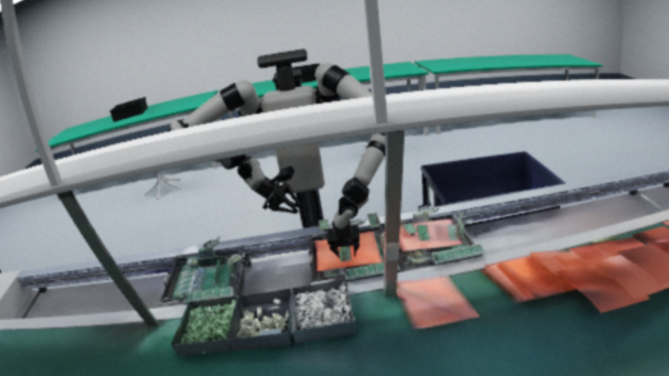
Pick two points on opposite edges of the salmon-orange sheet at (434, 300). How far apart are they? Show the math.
Actual size ≈ 17.6 cm
Edges: (401, 306), (464, 296)
Size in pixels = √((464 − 401)² + (306 − 296)²) = 64 px
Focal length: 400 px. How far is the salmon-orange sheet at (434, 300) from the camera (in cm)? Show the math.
Depth = focal length × actual size / size in pixels = 400 × 17.6 / 64 = 110.0 cm
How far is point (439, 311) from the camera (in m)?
1.005
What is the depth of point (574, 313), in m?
0.902
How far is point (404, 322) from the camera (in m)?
0.986
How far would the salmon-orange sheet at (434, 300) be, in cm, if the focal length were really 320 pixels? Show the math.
Depth = focal length × actual size / size in pixels = 320 × 17.6 / 64 = 88.0 cm
